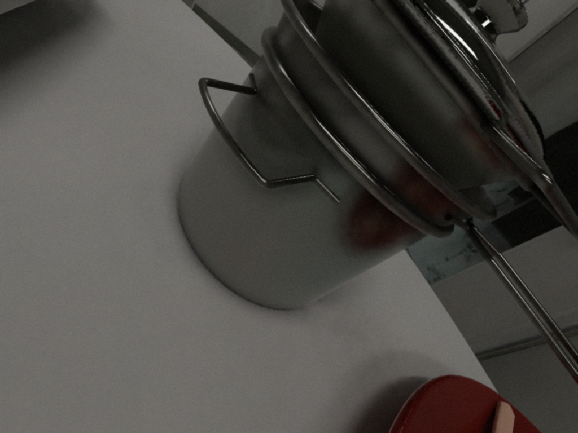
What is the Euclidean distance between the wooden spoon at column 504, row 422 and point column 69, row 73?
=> about 10.0 inches
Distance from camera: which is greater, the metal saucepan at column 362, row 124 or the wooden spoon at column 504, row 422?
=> the wooden spoon
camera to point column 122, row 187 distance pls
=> about 3.9 inches
